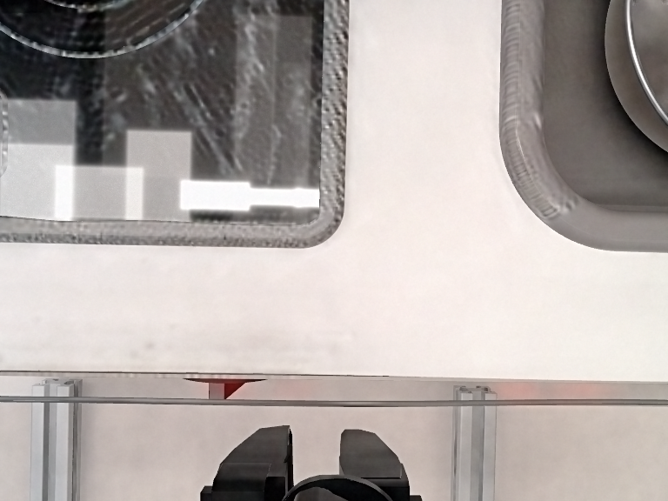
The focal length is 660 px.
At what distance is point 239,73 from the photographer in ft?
0.674

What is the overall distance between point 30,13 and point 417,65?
0.122m

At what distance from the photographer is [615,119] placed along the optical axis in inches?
10.53

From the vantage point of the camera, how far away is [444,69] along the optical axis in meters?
0.212

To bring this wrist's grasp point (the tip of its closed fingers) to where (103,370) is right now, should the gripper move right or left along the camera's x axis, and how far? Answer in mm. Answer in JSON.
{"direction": "left", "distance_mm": 68}

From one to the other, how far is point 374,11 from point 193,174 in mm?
78

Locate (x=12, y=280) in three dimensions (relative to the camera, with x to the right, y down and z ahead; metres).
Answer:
(-0.101, 0.009, 0.208)

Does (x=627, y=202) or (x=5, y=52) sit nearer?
(x=5, y=52)

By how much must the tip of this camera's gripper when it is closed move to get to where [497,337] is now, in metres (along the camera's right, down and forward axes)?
(0.058, -0.037, 0.017)

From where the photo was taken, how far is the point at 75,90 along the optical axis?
204mm

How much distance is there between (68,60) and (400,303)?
12.9 centimetres

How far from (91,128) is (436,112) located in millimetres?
108

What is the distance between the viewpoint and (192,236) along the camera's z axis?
0.674 ft

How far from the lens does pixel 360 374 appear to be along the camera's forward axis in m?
0.212

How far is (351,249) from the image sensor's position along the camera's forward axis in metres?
0.211

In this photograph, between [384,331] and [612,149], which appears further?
[612,149]

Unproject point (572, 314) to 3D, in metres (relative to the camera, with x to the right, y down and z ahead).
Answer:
(0.077, 0.021, 0.214)

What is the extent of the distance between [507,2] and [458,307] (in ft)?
0.321

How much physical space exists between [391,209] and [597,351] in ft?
0.268

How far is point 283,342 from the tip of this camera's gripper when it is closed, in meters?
0.040

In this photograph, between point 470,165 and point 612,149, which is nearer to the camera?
point 470,165

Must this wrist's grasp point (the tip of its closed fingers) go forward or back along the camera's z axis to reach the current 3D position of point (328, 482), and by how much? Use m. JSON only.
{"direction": "back", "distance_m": 0.057}

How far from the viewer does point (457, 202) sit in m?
0.212

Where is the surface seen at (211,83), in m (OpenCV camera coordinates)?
(-0.038, -0.052, 0.205)

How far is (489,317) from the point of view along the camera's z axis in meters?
0.213
